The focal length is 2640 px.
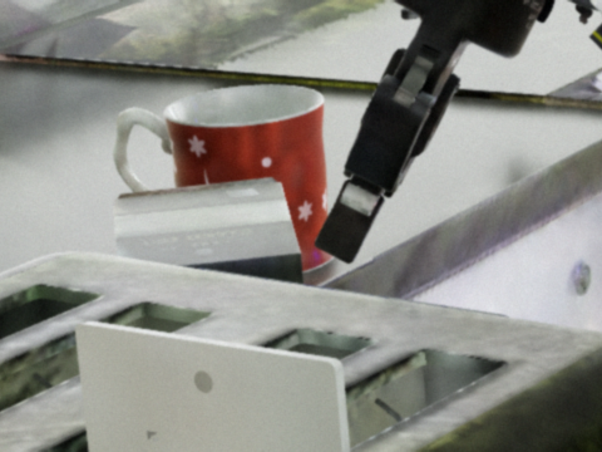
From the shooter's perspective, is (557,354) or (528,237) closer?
(557,354)

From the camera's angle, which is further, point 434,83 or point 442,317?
point 434,83

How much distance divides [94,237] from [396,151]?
389 mm

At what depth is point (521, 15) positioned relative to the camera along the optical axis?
4.182ft

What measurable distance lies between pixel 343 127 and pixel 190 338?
1.256m

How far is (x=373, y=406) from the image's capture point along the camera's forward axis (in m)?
0.780

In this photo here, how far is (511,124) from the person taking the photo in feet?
5.853

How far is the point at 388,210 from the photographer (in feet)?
5.284

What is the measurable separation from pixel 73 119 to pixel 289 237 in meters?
0.664

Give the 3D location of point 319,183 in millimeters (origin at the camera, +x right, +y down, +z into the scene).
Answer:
(10, -24, 1503)

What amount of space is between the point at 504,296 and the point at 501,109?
18.4cm

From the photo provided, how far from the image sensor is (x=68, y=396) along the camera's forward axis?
77.9cm

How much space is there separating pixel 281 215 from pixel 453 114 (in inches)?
21.19

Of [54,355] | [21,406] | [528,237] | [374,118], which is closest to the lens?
[21,406]

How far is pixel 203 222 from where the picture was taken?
1.302m

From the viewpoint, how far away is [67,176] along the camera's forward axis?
1.753 metres

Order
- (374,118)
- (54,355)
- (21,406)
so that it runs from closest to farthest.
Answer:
(21,406) → (54,355) → (374,118)

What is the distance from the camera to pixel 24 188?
1.732 metres

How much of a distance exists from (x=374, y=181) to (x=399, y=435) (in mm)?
561

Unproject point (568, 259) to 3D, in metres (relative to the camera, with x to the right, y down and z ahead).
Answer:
(0.178, 0.022, 1.757)

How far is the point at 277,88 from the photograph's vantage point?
1547 millimetres

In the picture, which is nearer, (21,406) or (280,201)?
(21,406)

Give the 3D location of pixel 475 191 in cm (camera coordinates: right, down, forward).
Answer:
(10.8, -2.1, 163.4)
